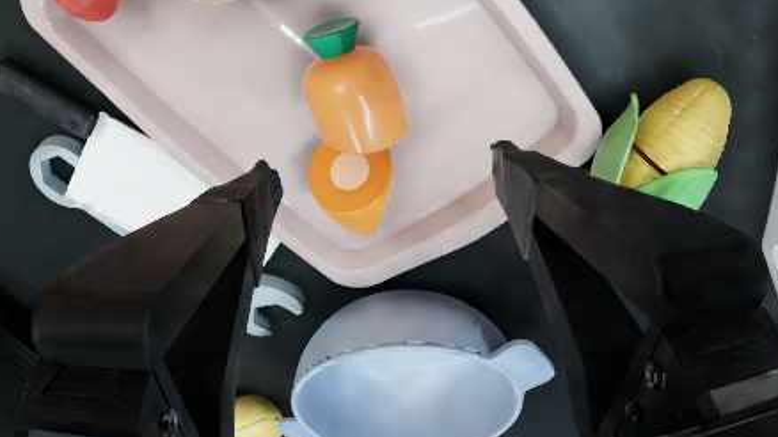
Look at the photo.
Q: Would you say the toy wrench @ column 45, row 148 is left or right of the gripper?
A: left
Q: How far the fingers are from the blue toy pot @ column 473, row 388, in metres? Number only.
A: 0.224
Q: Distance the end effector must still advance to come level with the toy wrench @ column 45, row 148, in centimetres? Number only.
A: 8.5
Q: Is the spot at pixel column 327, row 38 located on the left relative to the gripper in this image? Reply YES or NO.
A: YES
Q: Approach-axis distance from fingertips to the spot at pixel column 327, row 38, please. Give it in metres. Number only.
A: 0.058
